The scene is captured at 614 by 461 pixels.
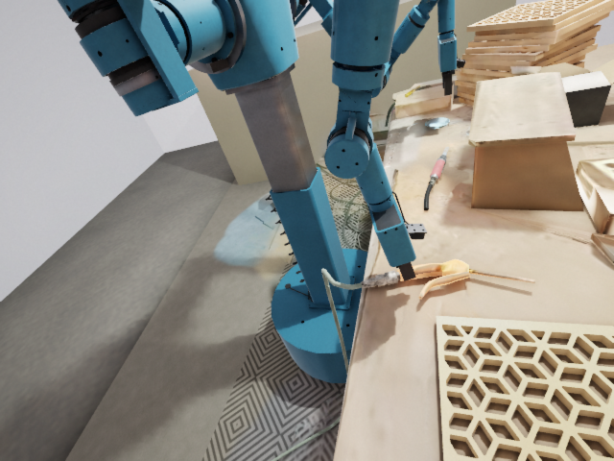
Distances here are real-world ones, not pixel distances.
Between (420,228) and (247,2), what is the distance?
1.793 feet

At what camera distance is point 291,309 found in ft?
4.269

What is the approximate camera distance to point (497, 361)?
46.1 cm

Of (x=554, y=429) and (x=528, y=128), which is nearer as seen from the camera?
(x=554, y=429)

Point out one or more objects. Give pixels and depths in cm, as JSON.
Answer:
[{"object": "light wooden lattice panel", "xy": [447, 323], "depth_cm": 52.5}, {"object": "orange air blow gun", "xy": [444, 270], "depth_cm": 59.7}, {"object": "stacked brown board", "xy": [499, 72], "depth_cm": 106.1}]

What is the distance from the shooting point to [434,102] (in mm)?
1236

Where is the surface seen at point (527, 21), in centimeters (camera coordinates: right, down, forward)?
(68.6, -65.0, 95.5)

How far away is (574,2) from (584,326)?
1.106 m

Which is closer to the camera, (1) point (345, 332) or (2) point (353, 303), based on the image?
(1) point (345, 332)

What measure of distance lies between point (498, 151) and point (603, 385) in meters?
0.464

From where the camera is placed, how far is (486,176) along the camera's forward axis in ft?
2.318

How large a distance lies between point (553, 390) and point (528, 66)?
99.0 cm

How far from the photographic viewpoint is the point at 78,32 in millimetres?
398

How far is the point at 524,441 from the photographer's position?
379mm

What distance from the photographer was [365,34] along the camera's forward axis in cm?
30.8

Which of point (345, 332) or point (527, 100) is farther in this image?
point (345, 332)

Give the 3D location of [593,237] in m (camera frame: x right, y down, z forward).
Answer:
(0.550, 0.014, 0.589)

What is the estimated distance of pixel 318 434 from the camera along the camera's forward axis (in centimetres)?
115.3
